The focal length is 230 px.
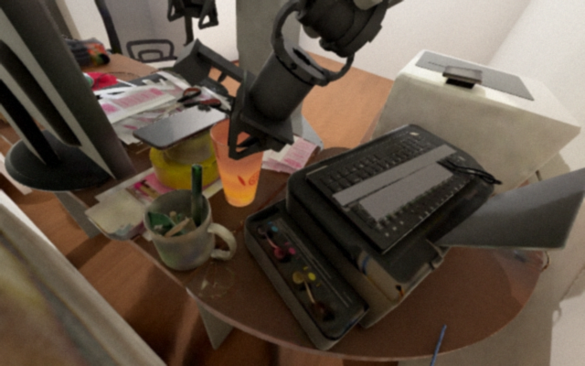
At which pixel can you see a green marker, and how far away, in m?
[195, 176], 0.311 m

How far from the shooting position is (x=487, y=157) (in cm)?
55.4

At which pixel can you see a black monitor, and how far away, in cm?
(29, 64), 25.4 cm

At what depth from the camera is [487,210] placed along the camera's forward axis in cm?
34.3

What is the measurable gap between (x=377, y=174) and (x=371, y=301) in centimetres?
18.3

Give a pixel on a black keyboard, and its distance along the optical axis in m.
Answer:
[355, 171], 0.366 m

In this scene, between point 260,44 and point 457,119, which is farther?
point 260,44

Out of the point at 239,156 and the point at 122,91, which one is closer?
the point at 239,156

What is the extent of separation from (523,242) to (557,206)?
0.088m

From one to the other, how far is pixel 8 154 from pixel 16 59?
1.020ft

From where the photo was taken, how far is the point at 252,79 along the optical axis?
11.61 inches

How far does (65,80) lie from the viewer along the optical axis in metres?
0.252

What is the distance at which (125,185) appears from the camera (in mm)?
446

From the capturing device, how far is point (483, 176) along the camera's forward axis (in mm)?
387

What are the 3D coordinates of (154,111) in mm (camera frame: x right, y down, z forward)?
(-346, -179, 581)

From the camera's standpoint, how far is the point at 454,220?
1.110 ft

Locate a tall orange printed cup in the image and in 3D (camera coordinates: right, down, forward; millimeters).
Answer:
[235,172], at (-90, -16, 365)

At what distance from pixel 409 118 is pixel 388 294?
484 millimetres

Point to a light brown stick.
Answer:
(189, 226)

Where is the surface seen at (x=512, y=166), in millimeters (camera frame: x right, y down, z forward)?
(510, -37, 539)

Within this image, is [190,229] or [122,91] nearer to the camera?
[190,229]

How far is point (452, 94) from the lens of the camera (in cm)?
52.3
